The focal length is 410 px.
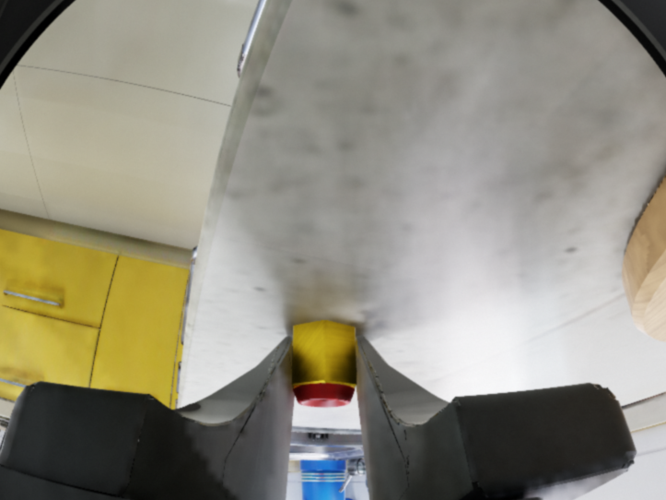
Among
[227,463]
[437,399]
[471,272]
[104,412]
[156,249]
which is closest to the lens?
[104,412]

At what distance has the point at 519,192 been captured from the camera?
0.252ft

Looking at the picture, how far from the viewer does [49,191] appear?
4.127 ft

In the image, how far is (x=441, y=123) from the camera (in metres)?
0.06

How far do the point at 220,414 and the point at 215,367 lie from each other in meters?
0.13

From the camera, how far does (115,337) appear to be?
129.2 centimetres

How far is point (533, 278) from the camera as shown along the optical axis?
0.11 metres

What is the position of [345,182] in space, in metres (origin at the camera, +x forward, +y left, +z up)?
(0.076, -0.002, 0.013)

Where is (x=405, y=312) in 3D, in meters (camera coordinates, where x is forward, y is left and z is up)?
(0.130, -0.024, -0.020)

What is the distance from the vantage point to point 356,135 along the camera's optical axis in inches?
2.60

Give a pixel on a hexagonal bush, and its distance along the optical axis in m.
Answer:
(336, 356), 0.131 m

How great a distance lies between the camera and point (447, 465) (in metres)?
0.04

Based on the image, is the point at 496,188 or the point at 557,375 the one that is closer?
the point at 496,188

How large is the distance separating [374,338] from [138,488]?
12.5cm

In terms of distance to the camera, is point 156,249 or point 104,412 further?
point 156,249

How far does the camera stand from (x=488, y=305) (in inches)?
4.94

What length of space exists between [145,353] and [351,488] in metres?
0.86

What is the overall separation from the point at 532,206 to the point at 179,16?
3.109 feet
